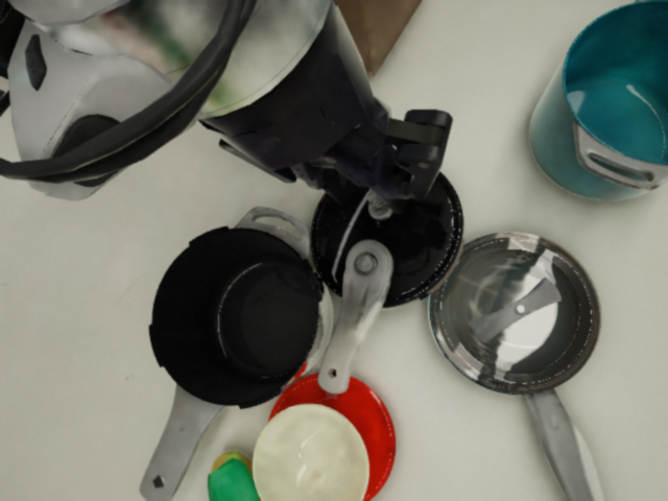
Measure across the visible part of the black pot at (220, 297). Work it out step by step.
Actual size ≈ 10.4 cm
Opposite edges: (157, 290), (263, 402)
Apparent size = sqrt((263 - 157)^2 + (402 - 290)^2) = 154 px
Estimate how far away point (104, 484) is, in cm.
34.7
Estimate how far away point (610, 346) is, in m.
0.31
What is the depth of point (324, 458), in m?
0.32
